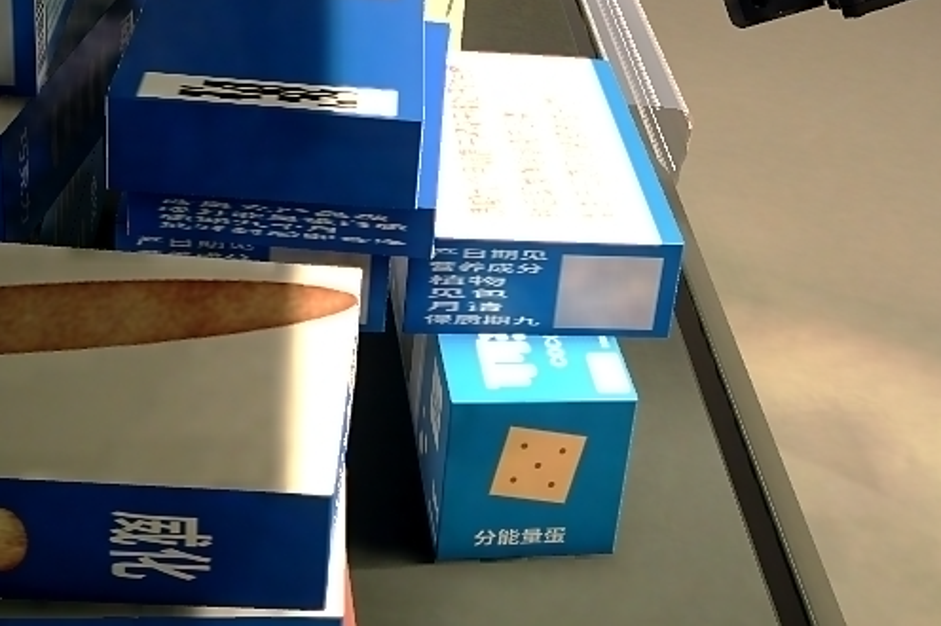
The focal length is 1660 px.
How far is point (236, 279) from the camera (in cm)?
35.4
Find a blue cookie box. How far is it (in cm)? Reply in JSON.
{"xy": [528, 486], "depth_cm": 44.2}
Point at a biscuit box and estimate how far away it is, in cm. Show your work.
Location: (266, 31)
Opposite edges: (121, 56), (424, 76)
Apparent size = √((424 − 121)² + (76 − 56)²) = 304 px
Real size ≈ 7.5 cm
Distance = focal length × real size ÷ apparent size = 1660 × 7.5 ÷ 304 = 41.0 cm
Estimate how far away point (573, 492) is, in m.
0.447
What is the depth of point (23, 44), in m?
0.420
